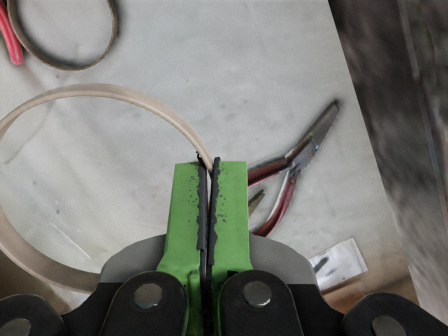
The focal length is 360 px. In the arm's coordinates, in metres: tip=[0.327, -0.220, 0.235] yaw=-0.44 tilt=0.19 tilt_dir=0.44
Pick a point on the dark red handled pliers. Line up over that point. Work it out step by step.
Dark red handled pliers: at (313, 141)
Going straight down, the gripper lands at: (191, 76)
Gap right in the picture ≈ 0.084 m
Gap up in the picture ≈ -0.045 m
Picture right, in the arm's axes = (cos(yaw), sin(yaw)) = (cos(-0.44), sin(-0.44)) = (0.905, -0.426)
Picture up, in the arm's axes = (-sin(yaw), cos(yaw)) = (0.426, 0.905)
Move = gap right × picture right + gap up × picture up = 0.084 × (0.905, -0.426) + (-0.045) × (0.426, 0.905) = (0.057, -0.077) m
Target = tip + move = (0.327, -0.220) + (0.057, -0.077) = (0.384, -0.297) m
Length of the move = √(0.057² + (-0.077)²) = 0.096 m
Lined up before the move (within 0.02 m)? 0.096 ≥ 0.02, so no
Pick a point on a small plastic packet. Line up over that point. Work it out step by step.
Small plastic packet: at (350, 260)
Going straight down, the gripper lands at: (191, 76)
Gap right in the picture ≈ 0.135 m
Gap up in the picture ≈ -0.164 m
Picture right, in the arm's axes = (cos(yaw), sin(yaw)) = (cos(-0.44), sin(-0.44)) = (0.905, -0.426)
Picture up, in the arm's axes = (-sin(yaw), cos(yaw)) = (0.426, 0.905)
Move = gap right × picture right + gap up × picture up = 0.135 × (0.905, -0.426) + (-0.164) × (0.426, 0.905) = (0.052, -0.206) m
Target = tip + move = (0.327, -0.220) + (0.052, -0.206) = (0.379, -0.426) m
Length of the move = √(0.052² + (-0.206)²) = 0.212 m
Lined up before the move (within 0.02 m)? 0.212 ≥ 0.02, so no
